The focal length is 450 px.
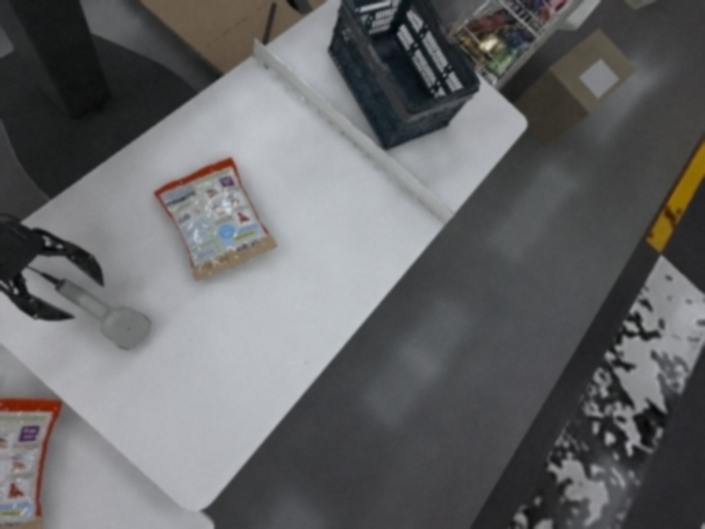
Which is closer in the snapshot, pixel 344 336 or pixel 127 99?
pixel 344 336

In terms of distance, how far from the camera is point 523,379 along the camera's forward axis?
183.6 centimetres

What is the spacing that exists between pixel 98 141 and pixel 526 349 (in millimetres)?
1759

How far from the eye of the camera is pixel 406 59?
115.0 cm

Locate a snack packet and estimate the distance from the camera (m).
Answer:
(493,21), 1.699 m

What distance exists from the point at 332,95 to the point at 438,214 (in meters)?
0.381

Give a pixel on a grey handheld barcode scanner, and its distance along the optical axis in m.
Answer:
(114, 328), 0.744 m

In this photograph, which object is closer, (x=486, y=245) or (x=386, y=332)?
(x=386, y=332)

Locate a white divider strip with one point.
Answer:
(375, 156)

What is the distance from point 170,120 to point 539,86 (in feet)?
5.597

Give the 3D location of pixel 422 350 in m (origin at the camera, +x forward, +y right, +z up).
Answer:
(1.755, 0.274, -0.339)

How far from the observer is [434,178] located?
1083mm

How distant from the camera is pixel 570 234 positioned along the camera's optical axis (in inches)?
82.58

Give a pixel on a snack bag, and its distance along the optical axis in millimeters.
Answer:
(214, 207), 870 millimeters

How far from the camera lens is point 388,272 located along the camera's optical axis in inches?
38.80

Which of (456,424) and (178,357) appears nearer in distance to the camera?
(178,357)

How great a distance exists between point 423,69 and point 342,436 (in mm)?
1218

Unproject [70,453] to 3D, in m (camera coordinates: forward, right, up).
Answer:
(0.782, -0.493, -0.332)

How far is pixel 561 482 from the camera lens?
1.758m

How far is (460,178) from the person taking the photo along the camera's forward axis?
3.621ft

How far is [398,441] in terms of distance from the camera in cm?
163.9

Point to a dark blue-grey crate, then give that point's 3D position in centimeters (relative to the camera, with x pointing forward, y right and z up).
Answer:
(397, 97), at (92.9, 9.3, 34.8)

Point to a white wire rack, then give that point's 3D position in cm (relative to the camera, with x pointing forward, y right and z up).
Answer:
(570, 10), at (131.1, 64.2, 74.7)
